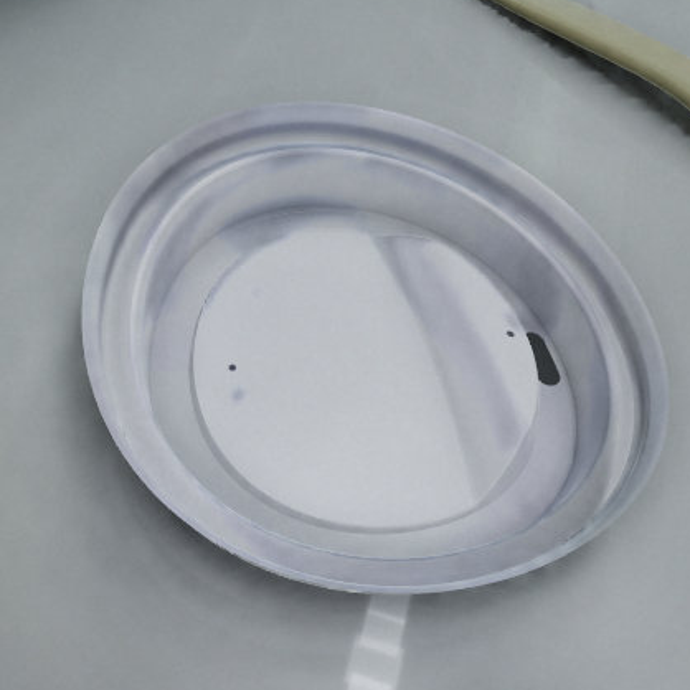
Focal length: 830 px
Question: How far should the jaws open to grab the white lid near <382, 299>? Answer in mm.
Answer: approximately 97mm

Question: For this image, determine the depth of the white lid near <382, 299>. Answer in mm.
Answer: approximately 157mm

